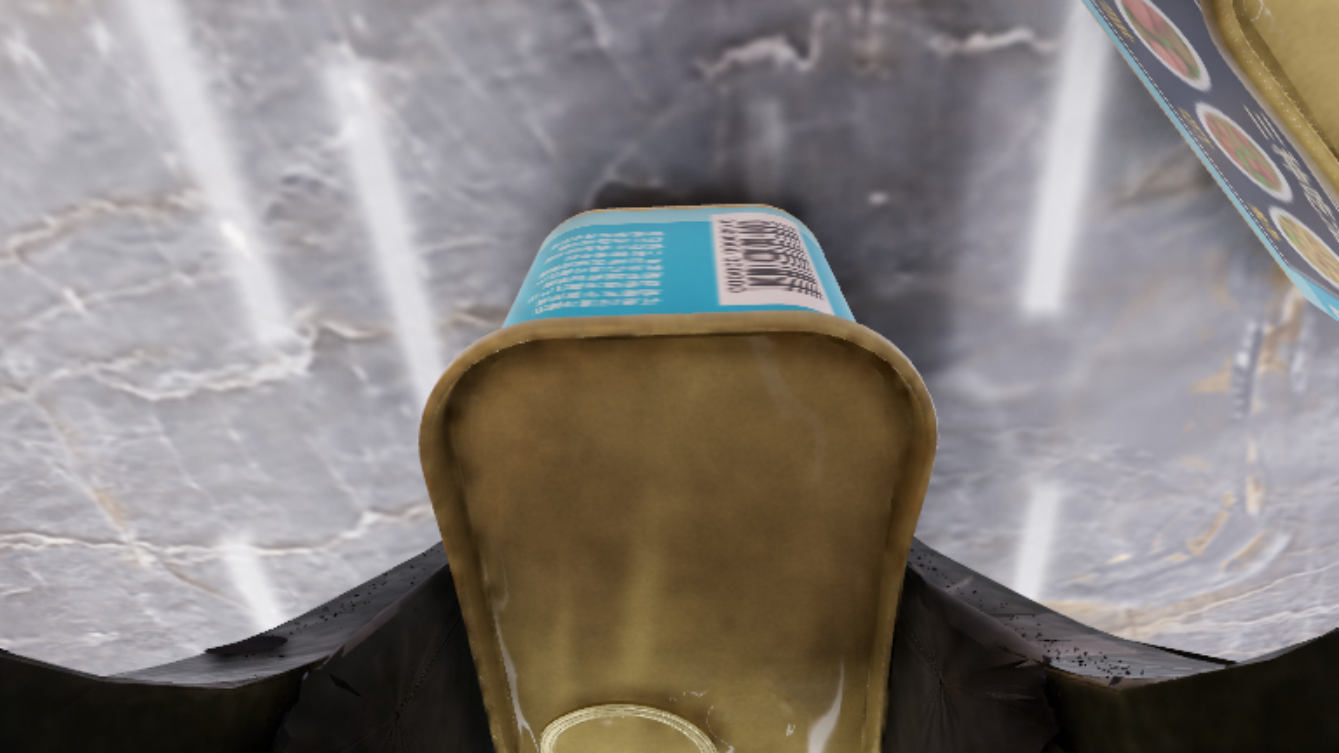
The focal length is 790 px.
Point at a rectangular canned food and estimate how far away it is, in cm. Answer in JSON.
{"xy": [736, 603], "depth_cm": 10.0}
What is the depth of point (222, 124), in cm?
11.7
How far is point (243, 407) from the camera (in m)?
0.14
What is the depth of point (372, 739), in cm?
7.7
